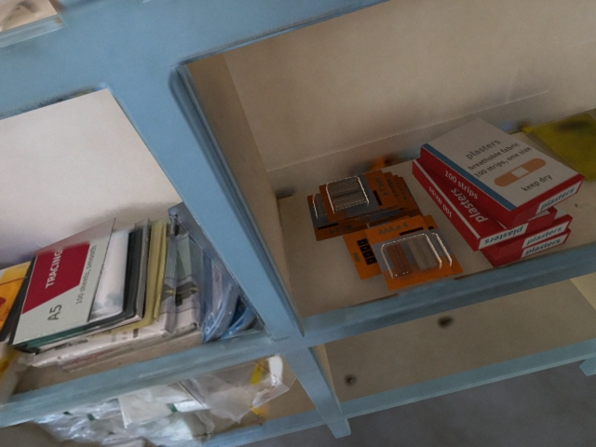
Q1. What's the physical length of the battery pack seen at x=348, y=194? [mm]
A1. 102 millimetres

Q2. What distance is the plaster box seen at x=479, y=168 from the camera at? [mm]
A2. 440 millimetres

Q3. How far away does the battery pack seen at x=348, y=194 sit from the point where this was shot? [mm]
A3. 531 millimetres

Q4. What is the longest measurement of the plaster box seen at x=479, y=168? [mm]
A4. 166 millimetres

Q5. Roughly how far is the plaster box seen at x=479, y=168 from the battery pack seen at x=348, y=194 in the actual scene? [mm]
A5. 177 millimetres

